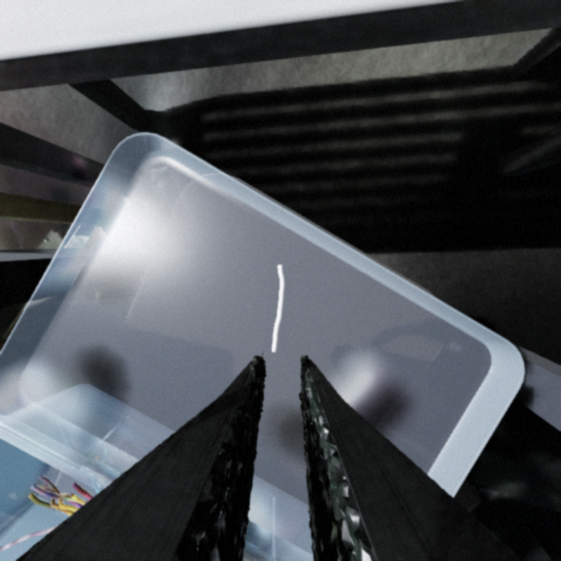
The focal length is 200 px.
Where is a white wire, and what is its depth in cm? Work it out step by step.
Pixel: (280, 302)
Edges: (275, 352), (282, 265)
Size in the image = √((282 − 275)² + (352 − 265)²) = 87 px
Actual size ≈ 5.6 cm
Distance = focal length × actual size ÷ size in the image = 200 × 5.6 ÷ 87 = 12.9 cm
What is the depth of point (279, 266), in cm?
12.9
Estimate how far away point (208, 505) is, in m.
0.032
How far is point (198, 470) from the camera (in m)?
0.036
